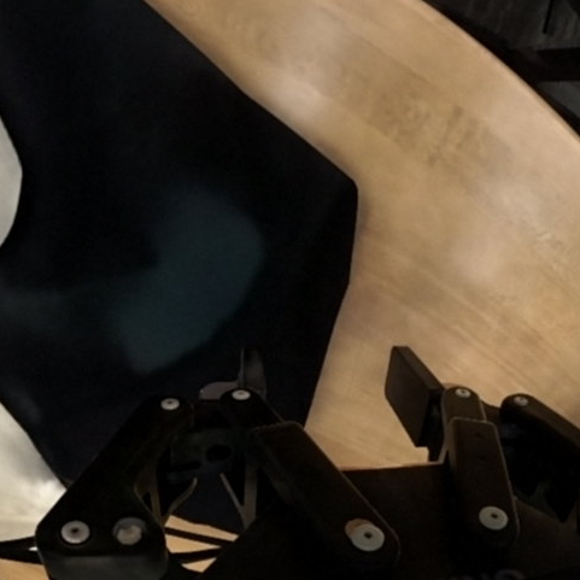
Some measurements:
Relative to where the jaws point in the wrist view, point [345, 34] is 123mm up.
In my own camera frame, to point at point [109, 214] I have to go up.
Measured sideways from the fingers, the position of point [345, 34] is 6mm right.
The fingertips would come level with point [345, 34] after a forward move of 10mm.
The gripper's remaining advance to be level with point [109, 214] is 12mm.
